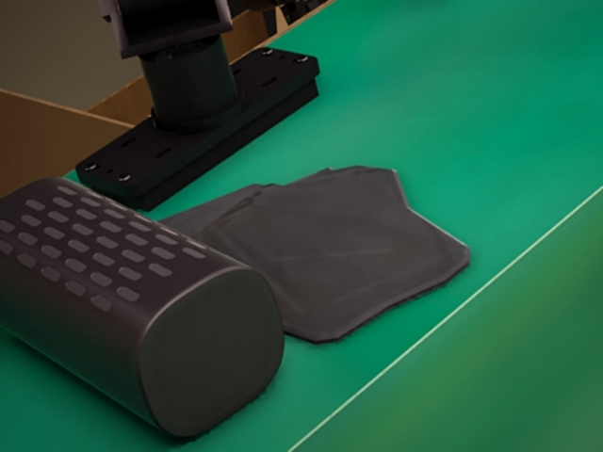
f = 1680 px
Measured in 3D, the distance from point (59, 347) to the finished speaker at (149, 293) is 91 mm.
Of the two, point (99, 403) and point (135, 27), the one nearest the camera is point (99, 403).
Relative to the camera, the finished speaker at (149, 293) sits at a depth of 921 mm.
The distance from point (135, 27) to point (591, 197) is 363 mm.
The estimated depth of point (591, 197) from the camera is 1071 mm.
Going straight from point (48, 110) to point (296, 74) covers 423 mm.
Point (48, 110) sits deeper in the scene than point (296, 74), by 349 mm.
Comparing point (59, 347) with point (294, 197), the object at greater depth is point (294, 197).
